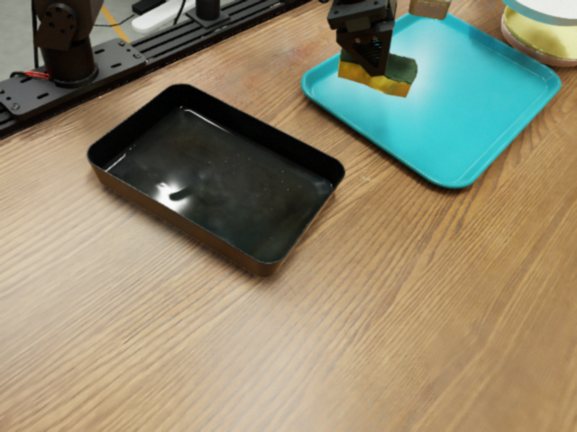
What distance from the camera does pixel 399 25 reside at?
2.886 ft

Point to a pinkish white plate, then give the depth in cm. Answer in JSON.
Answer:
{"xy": [522, 46], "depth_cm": 88.0}

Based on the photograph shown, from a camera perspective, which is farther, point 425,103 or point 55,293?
point 425,103

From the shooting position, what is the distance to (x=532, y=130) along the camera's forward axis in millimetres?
764

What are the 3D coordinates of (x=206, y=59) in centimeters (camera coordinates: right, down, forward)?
(-13.0, -24.8, 75.7)

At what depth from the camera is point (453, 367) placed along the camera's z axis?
500 millimetres

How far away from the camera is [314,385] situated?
1.537 ft

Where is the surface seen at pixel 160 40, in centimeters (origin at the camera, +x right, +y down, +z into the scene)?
(-20.0, -27.3, 74.4)

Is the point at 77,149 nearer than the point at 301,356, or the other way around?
the point at 301,356

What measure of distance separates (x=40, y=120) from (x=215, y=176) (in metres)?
0.247

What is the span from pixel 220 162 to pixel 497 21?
697 millimetres

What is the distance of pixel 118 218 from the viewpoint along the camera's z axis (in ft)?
1.820

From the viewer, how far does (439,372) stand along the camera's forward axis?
1.624 feet

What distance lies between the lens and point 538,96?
816 millimetres

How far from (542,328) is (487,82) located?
45.7 centimetres

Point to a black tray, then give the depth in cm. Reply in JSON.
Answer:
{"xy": [242, 202], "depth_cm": 58.4}

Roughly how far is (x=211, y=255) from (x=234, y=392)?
15.6 centimetres

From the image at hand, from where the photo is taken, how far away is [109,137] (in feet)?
1.892

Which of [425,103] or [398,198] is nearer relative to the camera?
[398,198]
